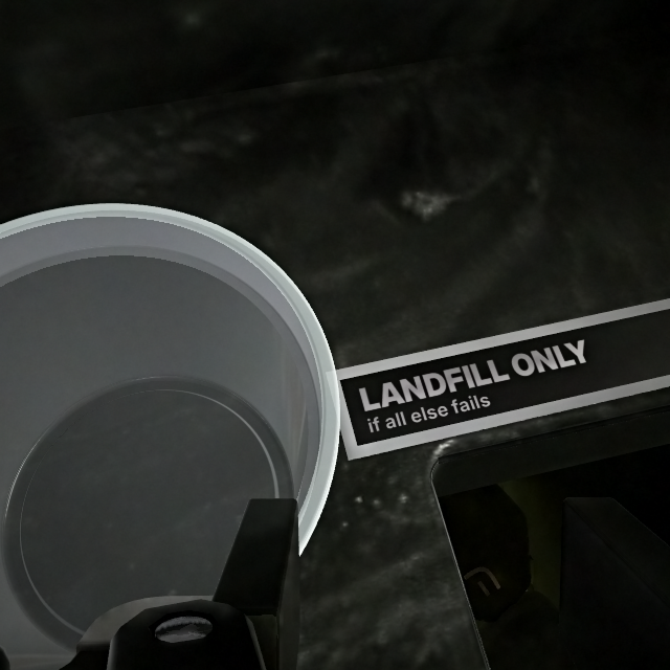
In camera coordinates, the surface at (545, 29) has a depth of 0.32 metres.
The vector from the surface at (596, 662) to the surface at (656, 631) has a length of 0.02 metres.
In the depth comparison of the surface at (50, 176) and the surface at (596, 662), the closer one is the surface at (596, 662).
